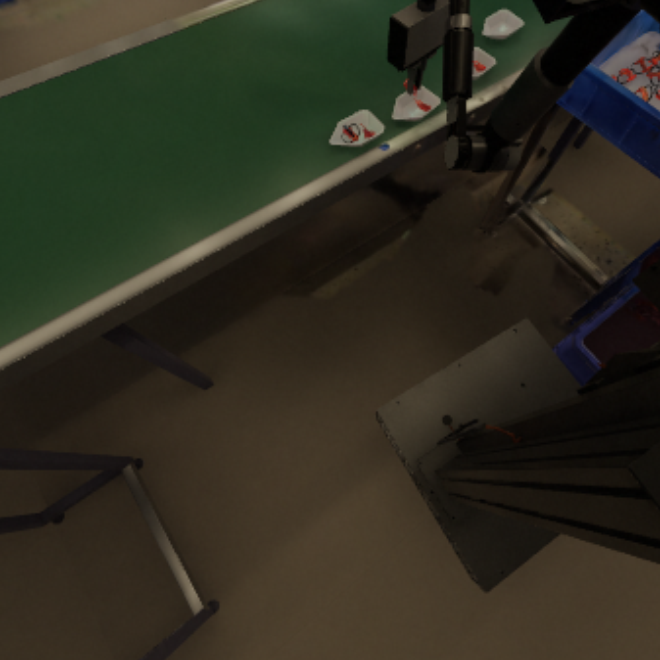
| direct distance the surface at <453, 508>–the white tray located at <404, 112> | 989 mm. |
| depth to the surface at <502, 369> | 1035 mm. |
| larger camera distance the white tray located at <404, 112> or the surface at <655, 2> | The white tray located at <404, 112>. |
